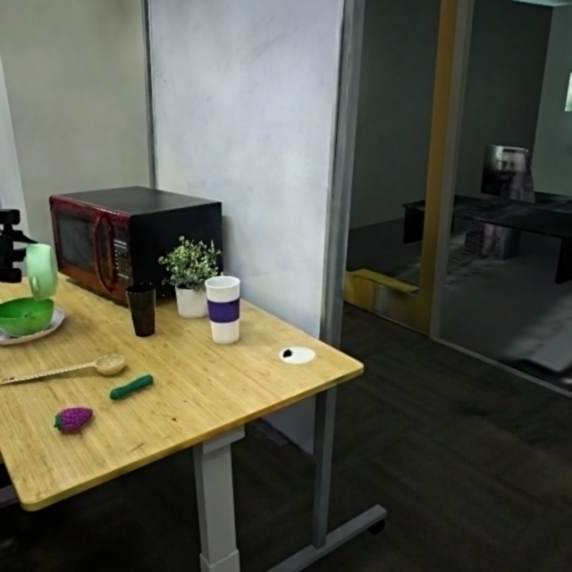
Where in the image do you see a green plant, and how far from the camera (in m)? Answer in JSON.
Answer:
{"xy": [188, 303], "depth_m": 1.545}

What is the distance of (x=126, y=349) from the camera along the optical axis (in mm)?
1385

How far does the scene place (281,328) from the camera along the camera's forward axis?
1.49 metres

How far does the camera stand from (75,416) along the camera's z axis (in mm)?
1041

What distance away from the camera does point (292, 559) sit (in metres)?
1.65

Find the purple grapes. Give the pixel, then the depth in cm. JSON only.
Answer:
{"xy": [76, 418], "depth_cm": 104.2}

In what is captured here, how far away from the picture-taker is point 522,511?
1.95m

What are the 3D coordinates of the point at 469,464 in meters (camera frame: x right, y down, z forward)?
(0.745, 0.724, 2.200)

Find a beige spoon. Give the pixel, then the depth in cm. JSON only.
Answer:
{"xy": [100, 364], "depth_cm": 127.8}

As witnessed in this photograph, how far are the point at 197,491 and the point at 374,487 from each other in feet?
3.54

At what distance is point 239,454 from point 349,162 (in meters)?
1.43

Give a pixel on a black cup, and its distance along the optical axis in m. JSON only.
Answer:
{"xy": [146, 310], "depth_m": 1.417}

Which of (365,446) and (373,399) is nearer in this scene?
(365,446)

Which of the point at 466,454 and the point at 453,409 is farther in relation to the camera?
the point at 453,409

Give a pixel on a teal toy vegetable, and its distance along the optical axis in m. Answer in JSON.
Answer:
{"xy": [140, 385], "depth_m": 1.187}

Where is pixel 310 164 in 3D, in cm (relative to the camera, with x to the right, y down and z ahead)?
(6.4, -31.9, 141.8)

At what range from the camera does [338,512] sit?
196.0cm

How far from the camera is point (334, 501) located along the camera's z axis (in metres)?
2.01

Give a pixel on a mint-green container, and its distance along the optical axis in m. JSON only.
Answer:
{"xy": [40, 262], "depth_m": 1.390}

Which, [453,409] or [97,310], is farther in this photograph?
[453,409]

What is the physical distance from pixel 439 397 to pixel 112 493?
1.56m

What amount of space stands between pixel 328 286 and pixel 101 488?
4.316 feet

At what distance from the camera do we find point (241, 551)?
1.80 m
